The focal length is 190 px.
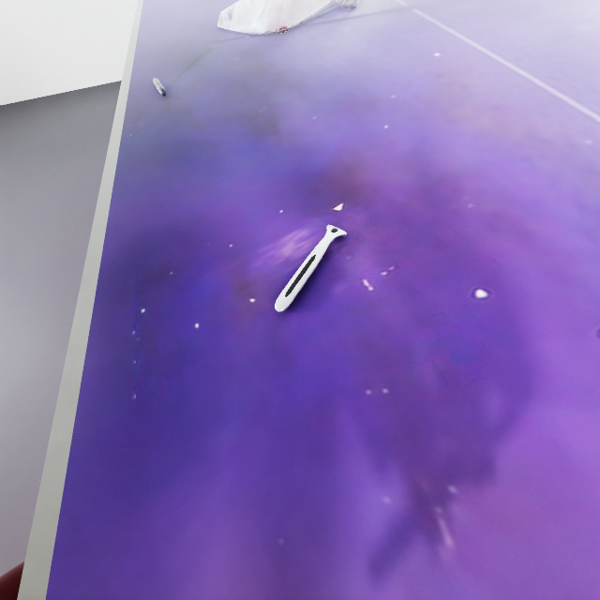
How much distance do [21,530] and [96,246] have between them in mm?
1323

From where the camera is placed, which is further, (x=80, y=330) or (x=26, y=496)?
(x=26, y=496)

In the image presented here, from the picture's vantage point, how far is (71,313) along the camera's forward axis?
106.2cm

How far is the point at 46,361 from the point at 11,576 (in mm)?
1231

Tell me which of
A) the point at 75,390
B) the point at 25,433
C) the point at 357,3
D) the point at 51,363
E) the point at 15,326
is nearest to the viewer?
the point at 75,390

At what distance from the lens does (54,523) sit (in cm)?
14.6

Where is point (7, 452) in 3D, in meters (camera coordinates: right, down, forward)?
(-1.265, 0.660, 0.821)

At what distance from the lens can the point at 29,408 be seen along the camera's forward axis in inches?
34.83

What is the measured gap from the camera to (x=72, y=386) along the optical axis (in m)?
0.183

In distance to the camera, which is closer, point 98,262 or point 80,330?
point 80,330

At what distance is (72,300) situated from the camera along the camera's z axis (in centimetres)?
109.4

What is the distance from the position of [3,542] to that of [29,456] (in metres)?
0.265

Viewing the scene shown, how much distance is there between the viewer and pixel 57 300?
3.605ft

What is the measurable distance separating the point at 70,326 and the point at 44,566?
4.564 feet

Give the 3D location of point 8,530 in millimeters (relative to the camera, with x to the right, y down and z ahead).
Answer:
(-1111, 878, 724)

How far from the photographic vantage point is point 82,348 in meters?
0.197

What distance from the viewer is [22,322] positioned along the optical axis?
3.459 ft
